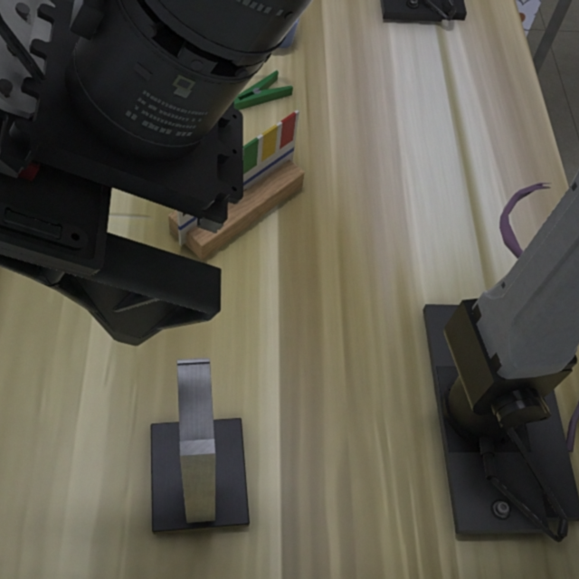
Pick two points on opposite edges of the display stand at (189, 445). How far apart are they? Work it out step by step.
Physical size ≈ 7.6 cm
Edges: (151, 448), (243, 441)
Size in pixels = sqrt((243 - 151)^2 + (448 - 441)^2) = 92 px
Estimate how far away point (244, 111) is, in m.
0.861
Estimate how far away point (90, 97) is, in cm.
27.1
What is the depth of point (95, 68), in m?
0.265
